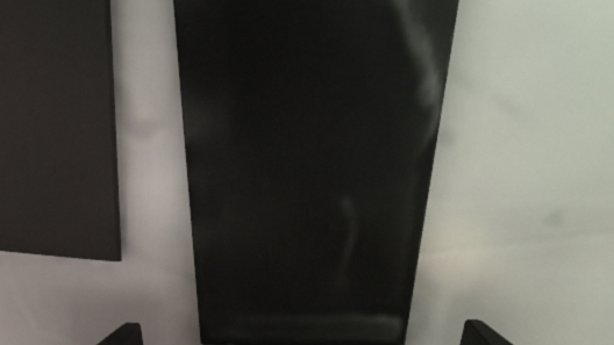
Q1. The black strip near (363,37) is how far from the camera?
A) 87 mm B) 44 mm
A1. A

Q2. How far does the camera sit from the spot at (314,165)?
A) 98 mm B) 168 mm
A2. A

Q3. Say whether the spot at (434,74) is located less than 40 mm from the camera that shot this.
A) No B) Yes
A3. A

